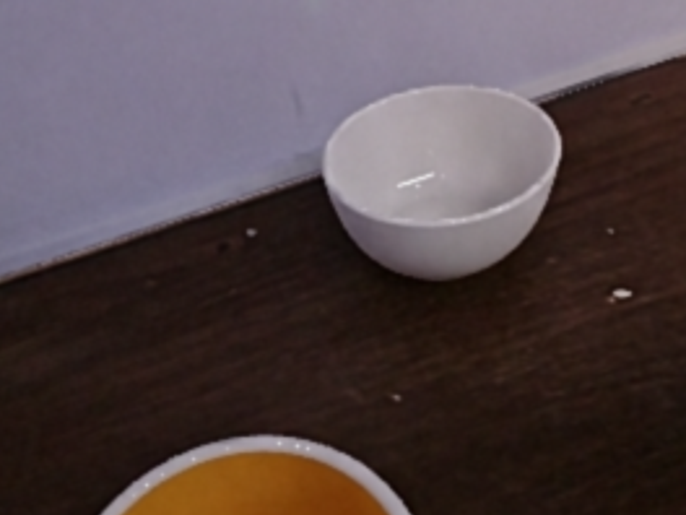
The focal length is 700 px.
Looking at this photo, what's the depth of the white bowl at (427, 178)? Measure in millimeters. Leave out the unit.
420
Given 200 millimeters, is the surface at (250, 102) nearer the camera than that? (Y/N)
N.
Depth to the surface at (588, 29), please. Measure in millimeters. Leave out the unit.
527
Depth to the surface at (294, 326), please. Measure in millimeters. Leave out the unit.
370
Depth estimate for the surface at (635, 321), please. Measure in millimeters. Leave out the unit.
342
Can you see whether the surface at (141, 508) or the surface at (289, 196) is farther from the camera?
surface at (289, 196)
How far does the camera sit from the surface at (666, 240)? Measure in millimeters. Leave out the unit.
380
